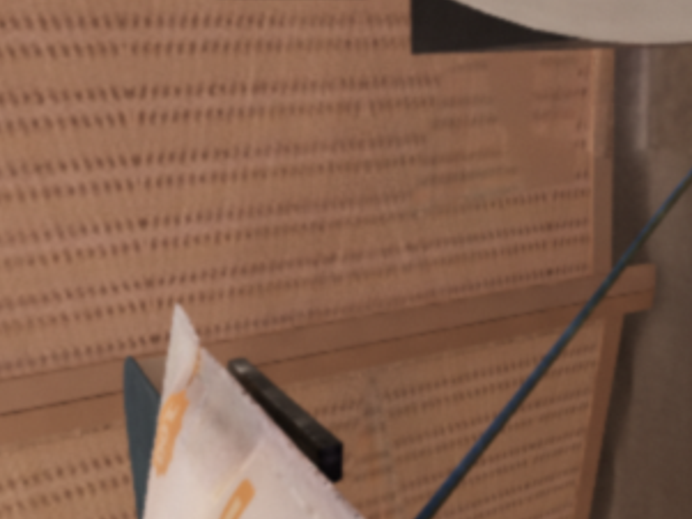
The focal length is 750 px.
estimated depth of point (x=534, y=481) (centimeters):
106.8
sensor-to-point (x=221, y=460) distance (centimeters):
23.0
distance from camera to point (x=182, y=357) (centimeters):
31.5
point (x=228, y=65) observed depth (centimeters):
74.6
